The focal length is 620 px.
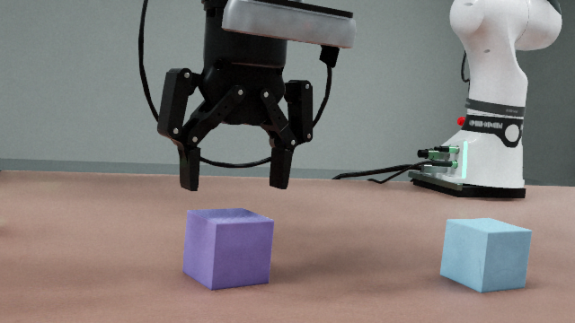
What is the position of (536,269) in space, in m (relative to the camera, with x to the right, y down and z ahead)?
(0.284, 0.124, 0.702)

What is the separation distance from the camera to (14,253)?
60.2 centimetres

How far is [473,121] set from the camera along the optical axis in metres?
1.235

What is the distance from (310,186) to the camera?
122.9 cm

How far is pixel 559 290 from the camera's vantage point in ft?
2.051

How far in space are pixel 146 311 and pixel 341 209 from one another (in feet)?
1.819

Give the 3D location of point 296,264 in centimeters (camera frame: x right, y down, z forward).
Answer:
(1.0, 10.8, 64.4)

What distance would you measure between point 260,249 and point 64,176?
0.667 meters

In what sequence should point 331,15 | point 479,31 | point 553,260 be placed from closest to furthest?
point 331,15 → point 553,260 → point 479,31

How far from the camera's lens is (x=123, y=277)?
554 millimetres

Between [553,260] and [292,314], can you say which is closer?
[292,314]

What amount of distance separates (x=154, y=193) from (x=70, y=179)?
0.175 meters

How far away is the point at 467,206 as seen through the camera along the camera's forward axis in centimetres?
112.4

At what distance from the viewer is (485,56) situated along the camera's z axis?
47.09 inches

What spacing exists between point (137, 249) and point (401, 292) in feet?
0.908

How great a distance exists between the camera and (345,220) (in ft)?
2.967

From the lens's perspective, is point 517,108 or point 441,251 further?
point 517,108
